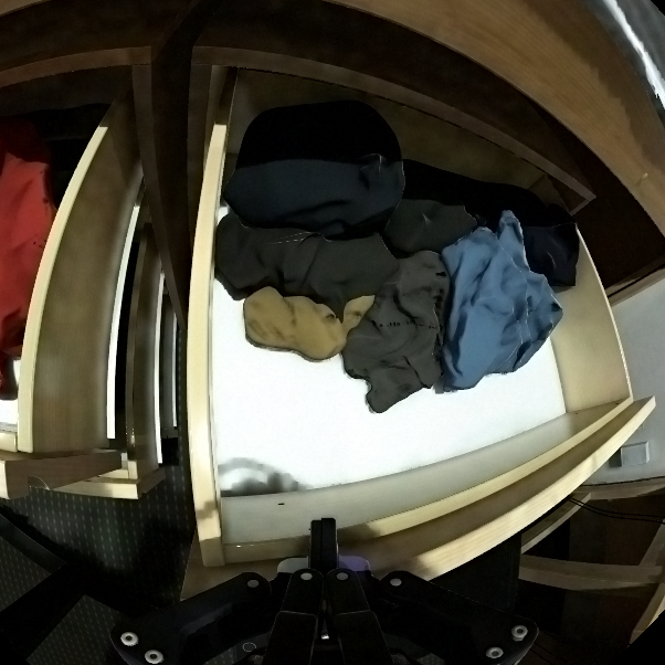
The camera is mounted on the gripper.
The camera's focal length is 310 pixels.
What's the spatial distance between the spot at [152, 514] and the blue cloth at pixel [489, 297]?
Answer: Roughly 88cm in a straight line.
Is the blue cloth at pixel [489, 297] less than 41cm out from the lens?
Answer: Yes.
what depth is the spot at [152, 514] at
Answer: Approximately 64cm.
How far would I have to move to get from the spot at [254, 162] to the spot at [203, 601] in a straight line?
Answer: I'd say 34cm.
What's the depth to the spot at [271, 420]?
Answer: 29cm from the camera.
